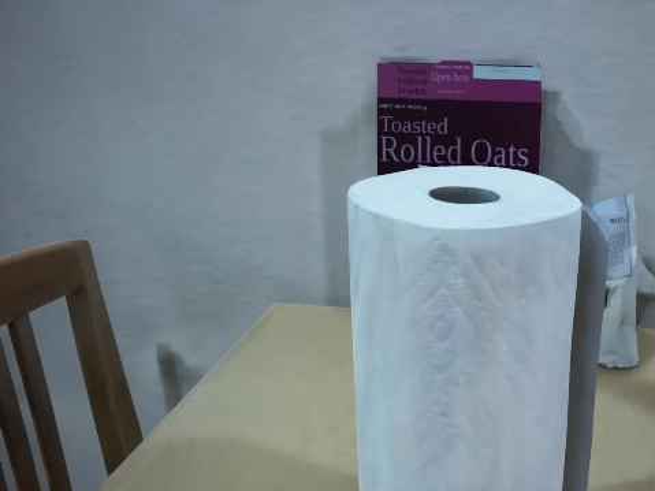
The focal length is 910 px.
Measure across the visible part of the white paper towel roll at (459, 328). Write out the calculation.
Actual size ~ 15.5 cm
Edges: (352, 328), (601, 328)
Size in the image = 601 - 352 = 249 px
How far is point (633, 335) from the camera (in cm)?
100.0
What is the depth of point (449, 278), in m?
0.488
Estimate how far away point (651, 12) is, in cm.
103.5
